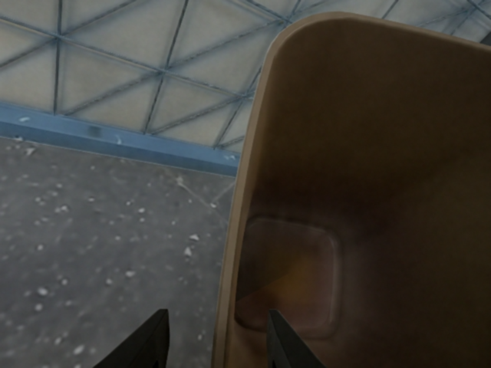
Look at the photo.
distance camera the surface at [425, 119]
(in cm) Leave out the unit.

19

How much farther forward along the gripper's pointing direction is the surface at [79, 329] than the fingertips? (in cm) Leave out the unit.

14

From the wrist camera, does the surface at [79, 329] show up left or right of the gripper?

left

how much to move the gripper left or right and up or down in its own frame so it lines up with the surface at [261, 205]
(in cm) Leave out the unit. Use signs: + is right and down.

[3, 6]

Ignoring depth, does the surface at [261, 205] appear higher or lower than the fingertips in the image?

higher

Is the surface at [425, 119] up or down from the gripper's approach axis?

up

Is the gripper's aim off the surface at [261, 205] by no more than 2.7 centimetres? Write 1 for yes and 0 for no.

0

